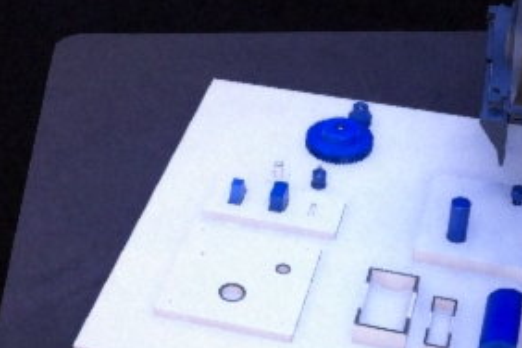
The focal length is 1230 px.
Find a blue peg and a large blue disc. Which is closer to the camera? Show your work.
Blue peg: pixel (459, 234), depth ≈ 99.5 cm
Large blue disc: pixel (330, 147), depth ≈ 111.6 cm
Comparison: 99.5 < 111.6
Answer: blue peg
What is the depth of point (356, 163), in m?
1.112
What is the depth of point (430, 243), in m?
1.001
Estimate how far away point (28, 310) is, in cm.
98.0
